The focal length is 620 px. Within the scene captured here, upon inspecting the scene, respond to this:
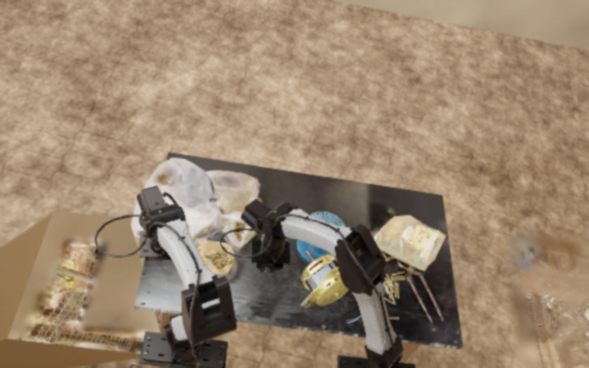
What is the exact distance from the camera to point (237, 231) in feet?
5.72

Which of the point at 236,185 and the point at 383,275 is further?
the point at 236,185

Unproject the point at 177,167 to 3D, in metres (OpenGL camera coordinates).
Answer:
(-0.339, 0.048, -1.796)

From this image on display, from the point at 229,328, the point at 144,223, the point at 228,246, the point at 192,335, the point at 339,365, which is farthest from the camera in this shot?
the point at 228,246

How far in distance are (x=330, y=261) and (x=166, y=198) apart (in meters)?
0.49

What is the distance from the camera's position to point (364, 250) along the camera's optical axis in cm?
141.2

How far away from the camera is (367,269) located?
1362mm

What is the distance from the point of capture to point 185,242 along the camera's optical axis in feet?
4.12

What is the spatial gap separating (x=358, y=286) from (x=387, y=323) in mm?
150

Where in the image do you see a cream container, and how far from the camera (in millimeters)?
(418,238), 1774 millimeters

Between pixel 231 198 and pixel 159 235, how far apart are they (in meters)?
0.52

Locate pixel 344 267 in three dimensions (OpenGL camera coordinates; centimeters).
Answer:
(11.0, -18.3, -135.6)

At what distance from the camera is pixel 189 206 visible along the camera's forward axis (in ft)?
5.66

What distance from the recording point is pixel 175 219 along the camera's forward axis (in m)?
1.31

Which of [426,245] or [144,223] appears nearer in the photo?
[144,223]

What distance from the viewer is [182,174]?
1.79m

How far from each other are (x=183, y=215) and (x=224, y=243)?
0.43m

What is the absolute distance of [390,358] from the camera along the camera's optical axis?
148.5cm
